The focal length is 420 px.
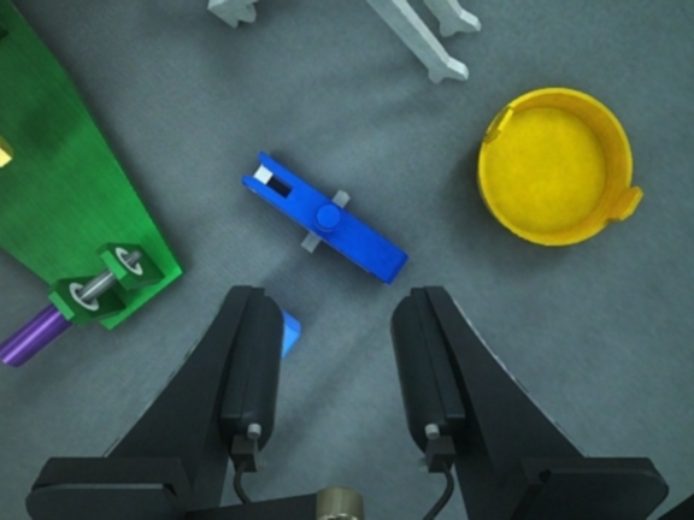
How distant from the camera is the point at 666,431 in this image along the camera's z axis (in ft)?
0.90

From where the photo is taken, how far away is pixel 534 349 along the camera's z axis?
0.27m

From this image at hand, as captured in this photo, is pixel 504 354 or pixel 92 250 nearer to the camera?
pixel 92 250

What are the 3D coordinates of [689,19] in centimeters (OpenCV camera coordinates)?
(21.3, -15.0, 27.3)

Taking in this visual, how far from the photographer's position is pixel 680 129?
273mm

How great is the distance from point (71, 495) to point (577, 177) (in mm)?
274

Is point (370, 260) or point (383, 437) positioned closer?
point (370, 260)

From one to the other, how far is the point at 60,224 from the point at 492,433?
239mm

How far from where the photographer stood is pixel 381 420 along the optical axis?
10.08 inches

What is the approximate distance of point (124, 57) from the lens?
0.24 m

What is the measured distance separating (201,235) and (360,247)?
95 mm

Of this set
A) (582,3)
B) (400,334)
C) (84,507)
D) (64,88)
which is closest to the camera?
(84,507)

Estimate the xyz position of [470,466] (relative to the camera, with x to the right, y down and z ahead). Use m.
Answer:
(0.028, 0.047, 0.097)

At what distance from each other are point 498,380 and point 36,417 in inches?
10.32

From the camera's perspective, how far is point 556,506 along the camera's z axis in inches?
2.93

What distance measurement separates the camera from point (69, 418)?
0.24 metres

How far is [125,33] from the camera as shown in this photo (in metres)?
0.24
